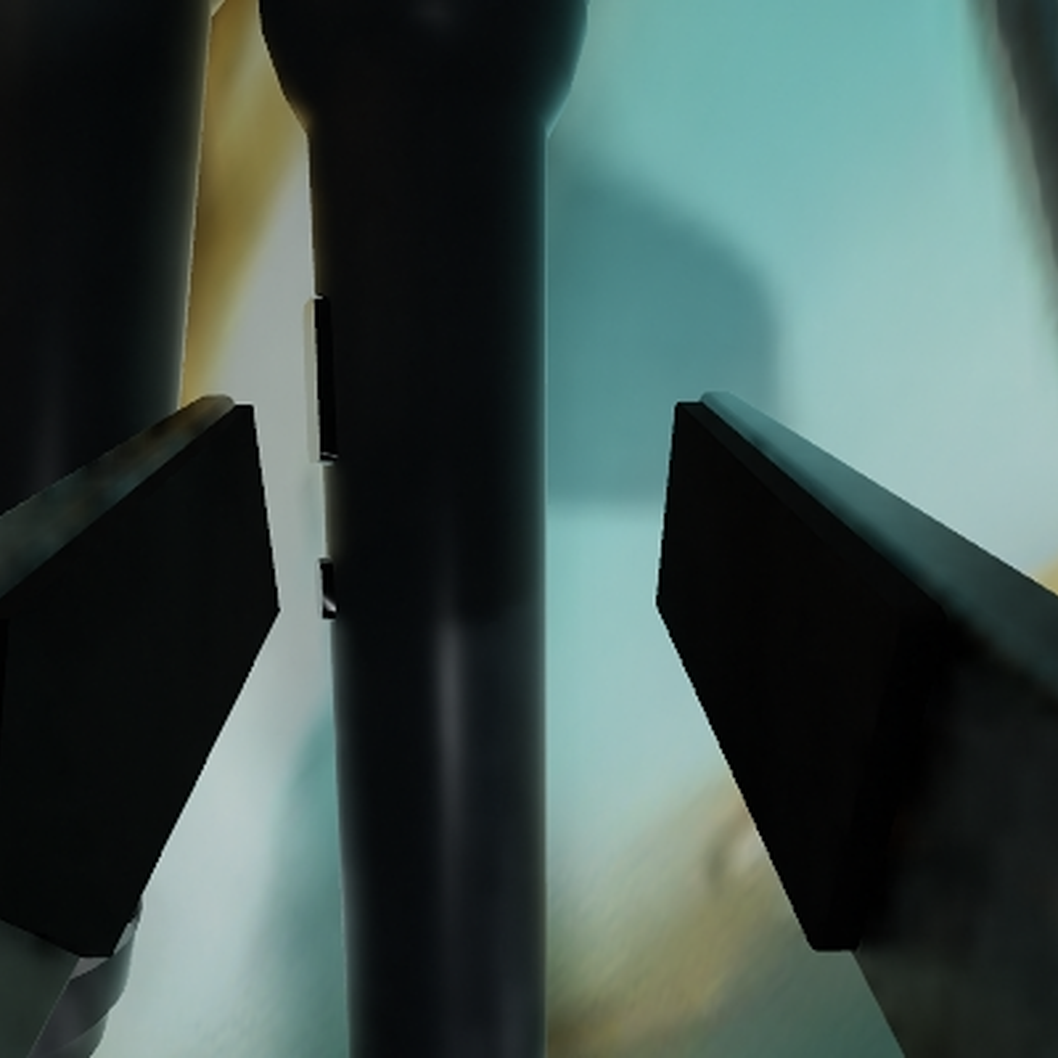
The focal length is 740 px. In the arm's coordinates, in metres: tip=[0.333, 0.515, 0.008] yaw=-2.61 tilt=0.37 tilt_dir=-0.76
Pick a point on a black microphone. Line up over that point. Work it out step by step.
Black microphone: at (390, 321)
Spot straight below the gripper: (473, 508)
Error right in the image ≈ -0.011 m
Error up in the image ≈ 0.025 m
Image right, in the arm's axes = (cos(yaw), sin(yaw)) = (cos(-2.61), sin(-2.61)) = (-0.862, -0.507)
Image up, in the arm's axes = (-sin(yaw), cos(yaw)) = (0.507, -0.862)
Move = error right · image right + error up · image up = -0.011 · (-0.862, -0.507) + 0.025 · (0.507, -0.862) = (0.022, -0.016) m
New position = tip + move = (0.333, 0.515) + (0.022, -0.016) = (0.355, 0.499) m
Distance to move = √(0.022² + (-0.016)²) = 0.027 m
Lined up before moving (within 0.02 m)? 0.027 ≥ 0.02, so no
